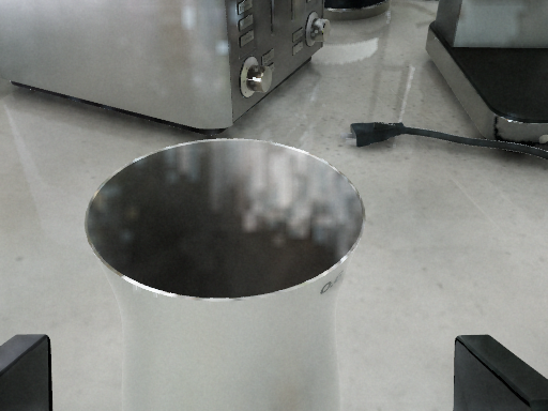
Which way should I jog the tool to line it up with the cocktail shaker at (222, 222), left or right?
Left.
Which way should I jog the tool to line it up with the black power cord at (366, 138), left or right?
Right.
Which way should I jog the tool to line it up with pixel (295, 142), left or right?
Right.
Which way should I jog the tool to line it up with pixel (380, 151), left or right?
Right.
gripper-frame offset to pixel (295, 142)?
Right by 24 mm / up by 62 mm / forward by 408 mm.
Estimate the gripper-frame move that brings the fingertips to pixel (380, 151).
Right by 98 mm / up by 55 mm / forward by 397 mm.
